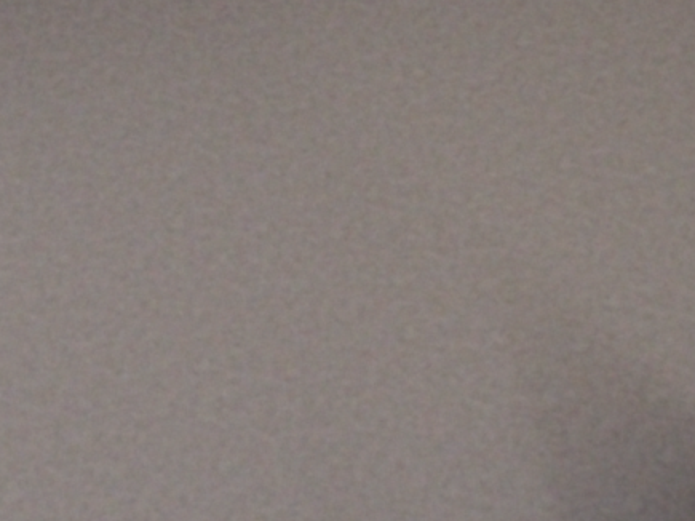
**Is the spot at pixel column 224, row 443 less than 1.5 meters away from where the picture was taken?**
nope

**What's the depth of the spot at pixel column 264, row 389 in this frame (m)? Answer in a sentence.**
By my estimate, the spot at pixel column 264, row 389 is 3.00 meters from the camera.

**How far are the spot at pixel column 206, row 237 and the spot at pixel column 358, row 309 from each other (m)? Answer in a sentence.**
The 3D distance between the spot at pixel column 206, row 237 and the spot at pixel column 358, row 309 comes to 0.25 meters.

